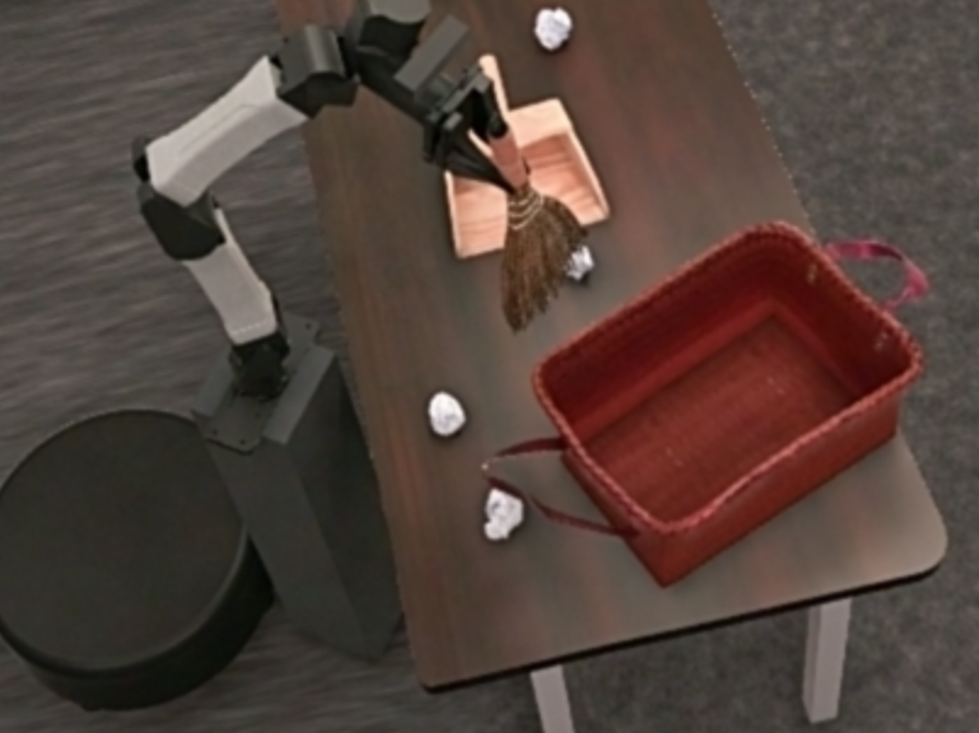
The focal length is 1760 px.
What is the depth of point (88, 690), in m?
2.620
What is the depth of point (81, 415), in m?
3.096
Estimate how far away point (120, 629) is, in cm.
260.0
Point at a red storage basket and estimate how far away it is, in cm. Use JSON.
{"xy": [785, 356], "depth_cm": 212.6}
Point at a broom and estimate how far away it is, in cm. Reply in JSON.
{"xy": [532, 225], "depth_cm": 187.1}
